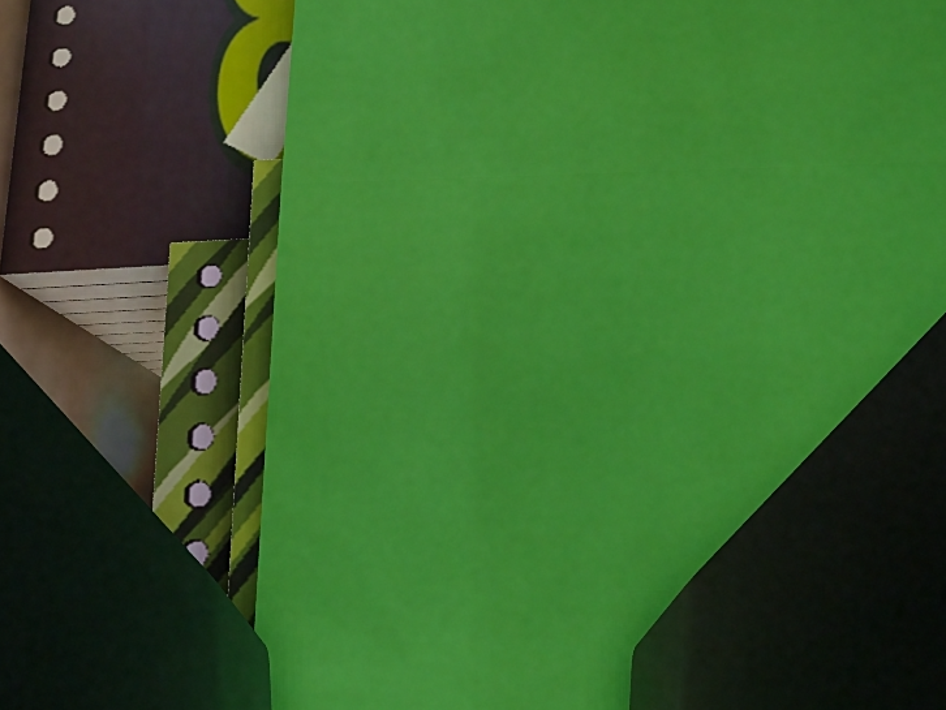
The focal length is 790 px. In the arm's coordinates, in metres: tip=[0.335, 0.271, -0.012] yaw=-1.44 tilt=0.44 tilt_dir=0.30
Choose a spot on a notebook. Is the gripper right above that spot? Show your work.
Notebook: pixel (117, 287)
Spot straight below the gripper: (463, 679)
Gap right in the image ≈ -0.053 m
Gap up in the image ≈ 0.054 m
Image right, in the arm's axes = (cos(yaw), sin(yaw)) = (cos(-1.44), sin(-1.44)) = (0.130, -0.991)
Image up, in the arm's axes = (-sin(yaw), cos(yaw)) = (0.991, 0.130)
Move = gap right * image right + gap up * image up = -0.053 * (0.130, -0.991) + 0.054 * (0.991, 0.130) = (0.047, 0.060) m
New position = tip + move = (0.335, 0.271) + (0.047, 0.060) = (0.382, 0.331) m
Distance to move = sqrt(0.047^2 + 0.060^2) = 0.076 m
Lined up (within 0.02 m)? 0.076 >= 0.02, so no
